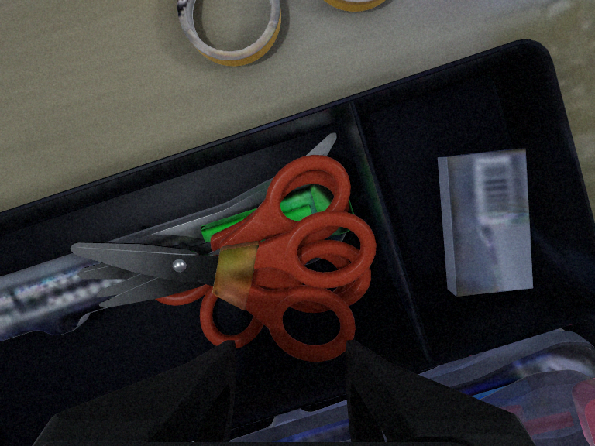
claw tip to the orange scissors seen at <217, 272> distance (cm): 3.6
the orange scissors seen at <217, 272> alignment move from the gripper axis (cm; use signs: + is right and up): (-2.3, 2.6)
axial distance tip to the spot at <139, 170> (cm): 1.4
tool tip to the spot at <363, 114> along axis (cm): 5.2
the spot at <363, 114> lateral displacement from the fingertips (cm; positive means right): 2.7
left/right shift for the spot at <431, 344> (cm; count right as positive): 4.9
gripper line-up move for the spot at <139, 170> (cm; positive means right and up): (-4.7, 5.7)
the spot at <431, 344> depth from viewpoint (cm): 17.6
